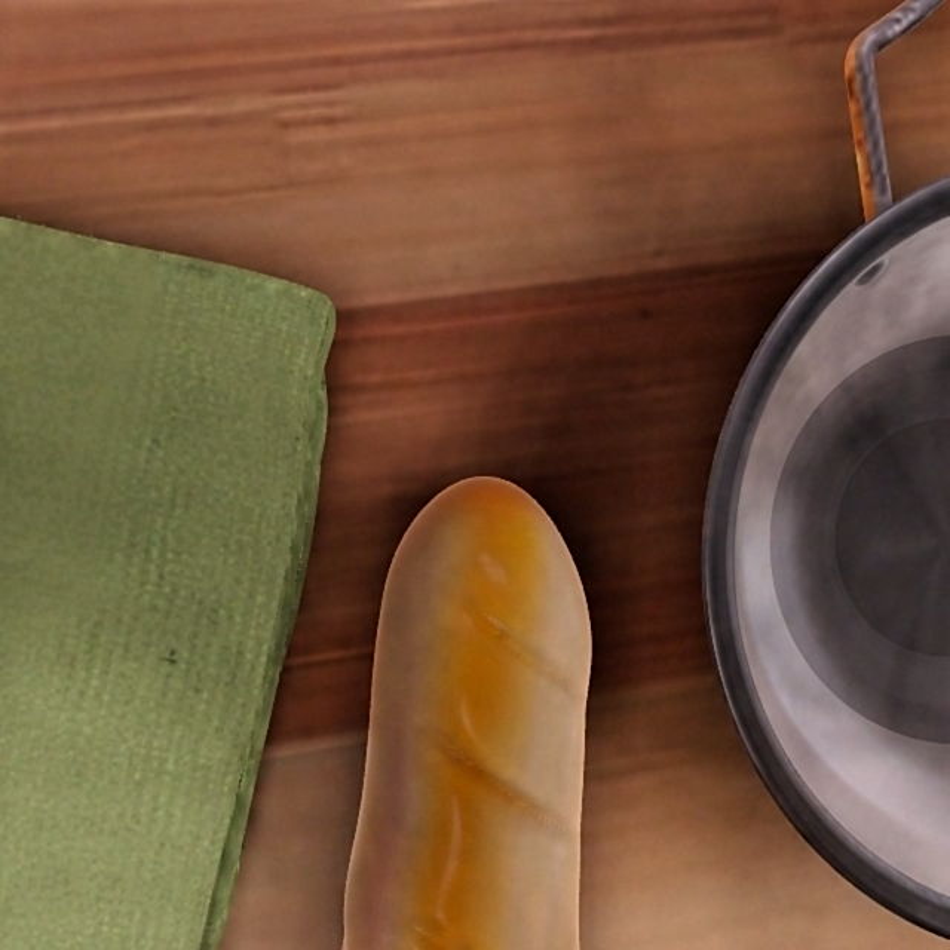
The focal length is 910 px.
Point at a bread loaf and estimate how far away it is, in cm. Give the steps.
Location: (484, 744)
Opposite edges: (369, 711), (584, 720)
Size in the image = sqrt((584 - 369)^2 + (720 - 711)^2) = 215 px
Actual size ≈ 2.7 cm
Depth = focal length * actual size / size in the image = 910 * 2.7 / 215 = 11.4 cm
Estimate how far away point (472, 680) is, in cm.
10.4
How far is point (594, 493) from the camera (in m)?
0.134
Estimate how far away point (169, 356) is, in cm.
11.9
